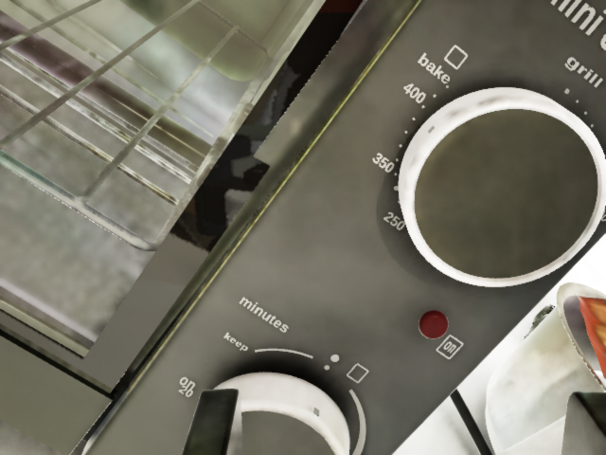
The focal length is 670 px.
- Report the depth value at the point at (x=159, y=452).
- The camera is 186 mm from the point at (x=159, y=452).
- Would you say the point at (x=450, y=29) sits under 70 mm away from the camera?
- No
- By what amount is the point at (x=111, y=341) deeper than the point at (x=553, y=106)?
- My estimate is 46 mm.
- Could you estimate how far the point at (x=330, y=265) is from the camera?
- Around 163 mm.
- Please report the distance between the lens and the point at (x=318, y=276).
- The depth is 164 mm.
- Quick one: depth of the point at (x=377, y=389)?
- Depth: 176 mm.
